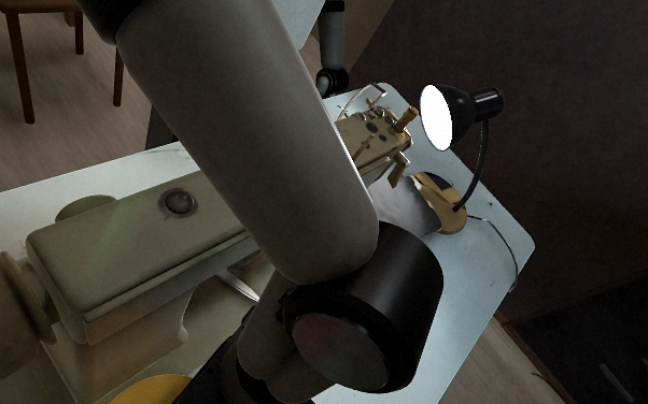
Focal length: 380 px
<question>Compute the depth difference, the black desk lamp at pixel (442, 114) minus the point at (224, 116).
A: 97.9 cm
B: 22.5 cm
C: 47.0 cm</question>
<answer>C</answer>
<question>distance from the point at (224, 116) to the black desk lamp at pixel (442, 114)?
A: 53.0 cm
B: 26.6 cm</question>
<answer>A</answer>
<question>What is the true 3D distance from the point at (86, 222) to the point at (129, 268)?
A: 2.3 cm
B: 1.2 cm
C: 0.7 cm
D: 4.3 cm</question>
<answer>D</answer>
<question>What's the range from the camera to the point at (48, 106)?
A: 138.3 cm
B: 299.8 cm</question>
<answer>A</answer>
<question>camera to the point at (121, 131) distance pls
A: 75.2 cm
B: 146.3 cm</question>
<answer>B</answer>
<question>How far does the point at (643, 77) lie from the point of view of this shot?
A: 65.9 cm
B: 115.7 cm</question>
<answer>B</answer>
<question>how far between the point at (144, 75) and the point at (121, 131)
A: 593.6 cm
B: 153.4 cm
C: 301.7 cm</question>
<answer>B</answer>
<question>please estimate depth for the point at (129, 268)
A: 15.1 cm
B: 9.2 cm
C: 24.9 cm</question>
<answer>C</answer>
